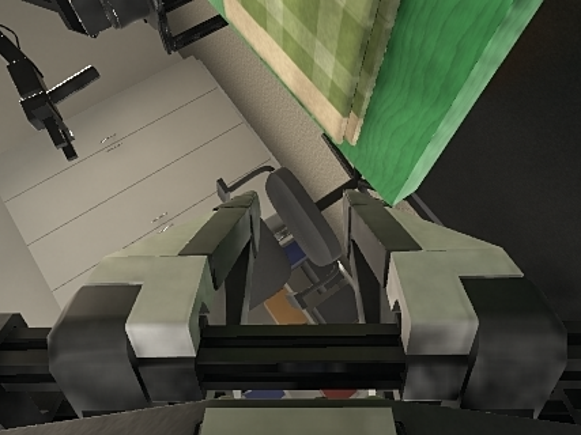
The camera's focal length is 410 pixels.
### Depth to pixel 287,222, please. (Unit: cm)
Roughly 200.1 cm.

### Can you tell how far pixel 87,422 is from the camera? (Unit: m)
Roughly 0.062 m.

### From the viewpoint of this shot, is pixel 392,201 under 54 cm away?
Yes.

